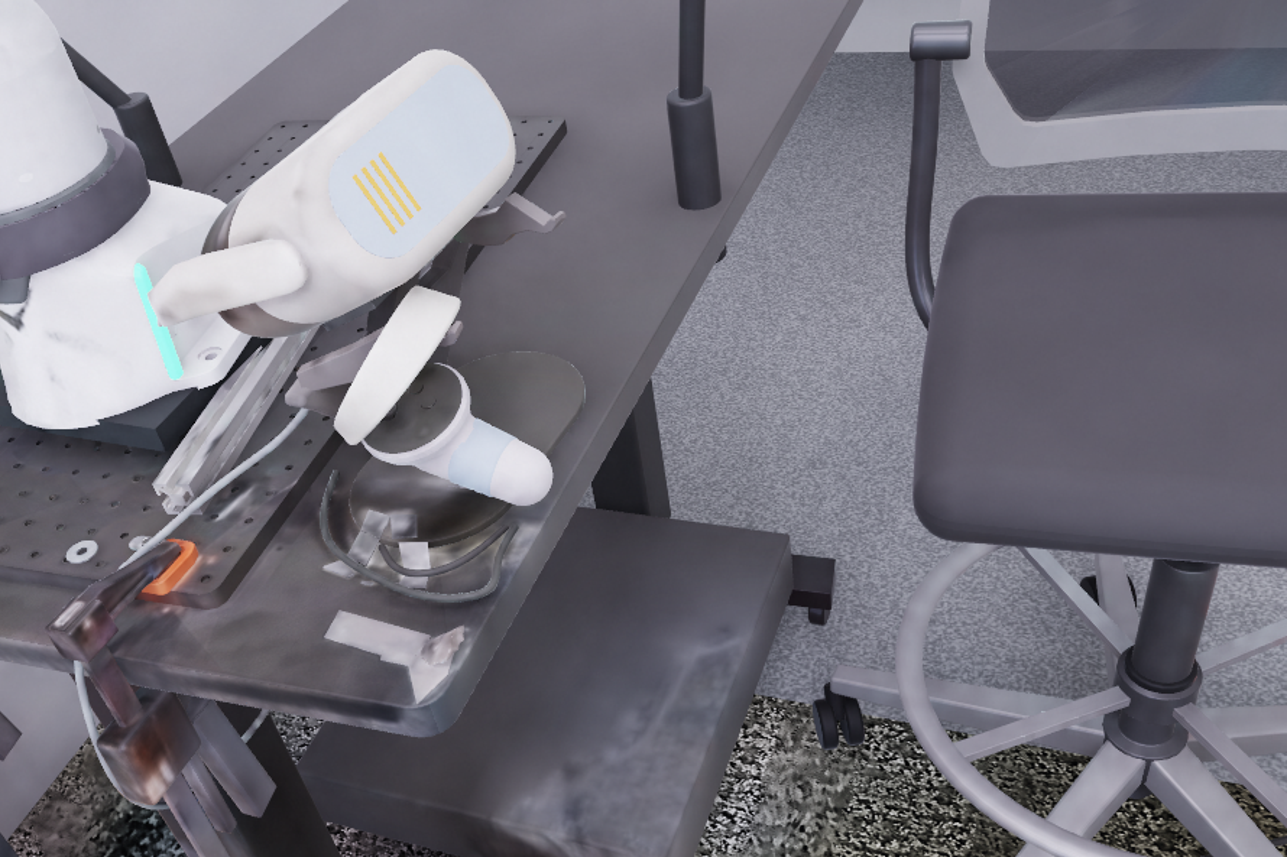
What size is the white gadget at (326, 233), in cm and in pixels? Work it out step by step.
Actual size ≈ 19.2 cm
Endpoints: (222, 319), (495, 97)
Size in the image = √((495 - 222)² + (319 - 97)²) = 352 px
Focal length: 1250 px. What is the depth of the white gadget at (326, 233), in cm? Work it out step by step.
Depth = focal length × actual size / size in the image = 1250 × 19.2 / 352 = 68.2 cm
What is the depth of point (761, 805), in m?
1.540
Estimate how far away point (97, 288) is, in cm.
75.7
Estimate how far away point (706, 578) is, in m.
1.568
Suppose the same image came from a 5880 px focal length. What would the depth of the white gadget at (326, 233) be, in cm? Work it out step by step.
Depth = focal length × actual size / size in the image = 5880 × 19.2 / 352 = 320.7 cm
